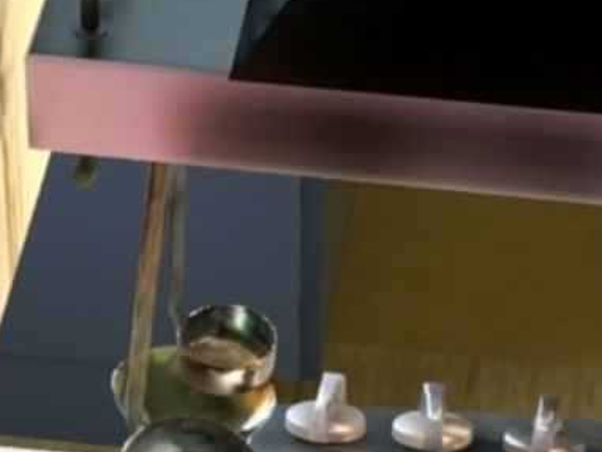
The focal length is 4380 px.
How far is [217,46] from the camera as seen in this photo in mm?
1791

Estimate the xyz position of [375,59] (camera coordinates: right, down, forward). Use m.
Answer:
(0.030, -0.067, 1.757)

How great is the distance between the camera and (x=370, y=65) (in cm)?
176.0

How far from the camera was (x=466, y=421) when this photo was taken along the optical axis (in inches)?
109.82

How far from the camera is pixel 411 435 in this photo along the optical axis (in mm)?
2764

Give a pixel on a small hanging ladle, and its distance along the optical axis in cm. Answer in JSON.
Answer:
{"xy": [212, 356], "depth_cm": 225.8}

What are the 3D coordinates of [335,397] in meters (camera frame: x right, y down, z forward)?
(0.022, 0.109, 2.783)

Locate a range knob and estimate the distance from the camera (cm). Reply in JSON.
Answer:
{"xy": [430, 430], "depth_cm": 275.7}

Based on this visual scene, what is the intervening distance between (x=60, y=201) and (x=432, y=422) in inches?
49.49

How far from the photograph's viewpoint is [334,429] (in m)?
2.767

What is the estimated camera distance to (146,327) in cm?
213.8

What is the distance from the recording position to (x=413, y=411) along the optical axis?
110.25 inches

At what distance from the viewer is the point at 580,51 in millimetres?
1741
